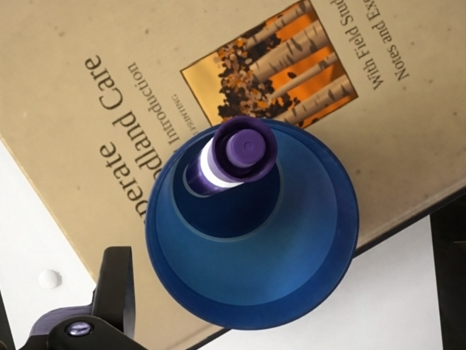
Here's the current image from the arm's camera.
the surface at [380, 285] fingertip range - 25.8 cm
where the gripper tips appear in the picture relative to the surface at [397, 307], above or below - above
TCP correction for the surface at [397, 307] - 12.1 cm right, then 14.2 cm down
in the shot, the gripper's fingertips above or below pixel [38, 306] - above
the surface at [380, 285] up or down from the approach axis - down
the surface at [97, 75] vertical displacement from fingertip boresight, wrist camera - 3.5 cm up
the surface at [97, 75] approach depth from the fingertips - 11.7 cm
